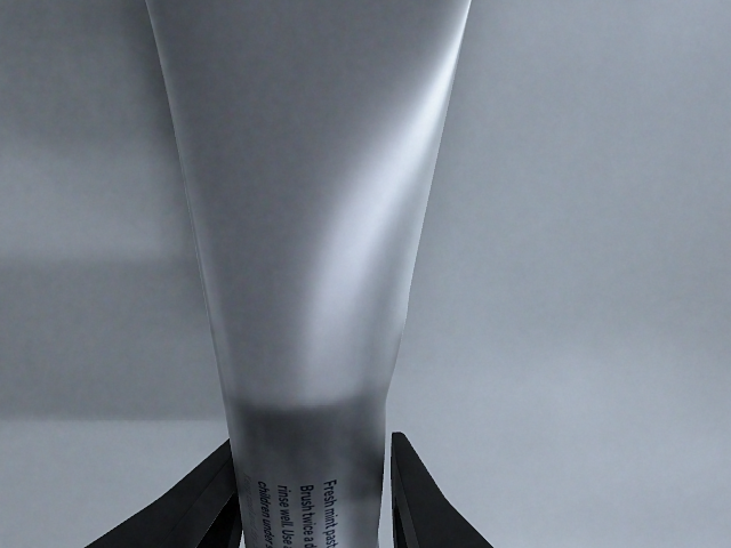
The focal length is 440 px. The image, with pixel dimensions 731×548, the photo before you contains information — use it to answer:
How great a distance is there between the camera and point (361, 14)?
6.8cm

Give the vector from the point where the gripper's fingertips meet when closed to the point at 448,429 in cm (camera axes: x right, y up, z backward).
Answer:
(4.5, -1.4, -5.6)

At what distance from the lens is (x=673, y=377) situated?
0.524 ft

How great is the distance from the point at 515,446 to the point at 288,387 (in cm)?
13.4

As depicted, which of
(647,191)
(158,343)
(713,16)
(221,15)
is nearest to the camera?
(221,15)

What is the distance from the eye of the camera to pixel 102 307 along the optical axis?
14.8 centimetres

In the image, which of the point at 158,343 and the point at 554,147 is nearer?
the point at 554,147

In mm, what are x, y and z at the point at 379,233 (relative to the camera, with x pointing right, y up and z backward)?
(2, 7, -77)

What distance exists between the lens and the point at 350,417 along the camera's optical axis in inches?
3.38

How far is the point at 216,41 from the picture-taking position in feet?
0.229

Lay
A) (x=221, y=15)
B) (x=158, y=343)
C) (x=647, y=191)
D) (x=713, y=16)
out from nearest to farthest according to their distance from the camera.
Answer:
(x=221, y=15), (x=713, y=16), (x=647, y=191), (x=158, y=343)

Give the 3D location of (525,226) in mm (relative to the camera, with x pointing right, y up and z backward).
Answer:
(47, 14, -131)

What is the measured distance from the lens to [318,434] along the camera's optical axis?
8.4cm

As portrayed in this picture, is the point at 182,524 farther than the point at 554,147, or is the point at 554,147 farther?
the point at 554,147

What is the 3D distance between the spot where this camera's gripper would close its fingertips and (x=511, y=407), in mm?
83

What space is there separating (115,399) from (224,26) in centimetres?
15.2

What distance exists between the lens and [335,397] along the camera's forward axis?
83 millimetres

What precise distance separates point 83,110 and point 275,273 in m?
0.083

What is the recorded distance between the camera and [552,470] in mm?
187

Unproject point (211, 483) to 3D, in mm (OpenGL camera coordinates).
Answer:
(-31, -43, -90)

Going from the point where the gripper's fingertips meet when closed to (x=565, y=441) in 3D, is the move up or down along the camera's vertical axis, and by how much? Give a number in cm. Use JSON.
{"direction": "down", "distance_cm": 2.0}

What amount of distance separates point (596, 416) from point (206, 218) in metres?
0.163

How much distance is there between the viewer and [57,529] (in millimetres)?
216

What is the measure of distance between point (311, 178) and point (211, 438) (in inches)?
5.74

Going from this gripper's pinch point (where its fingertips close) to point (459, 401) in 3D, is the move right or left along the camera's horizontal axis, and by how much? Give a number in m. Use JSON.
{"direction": "right", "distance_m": 0.048}
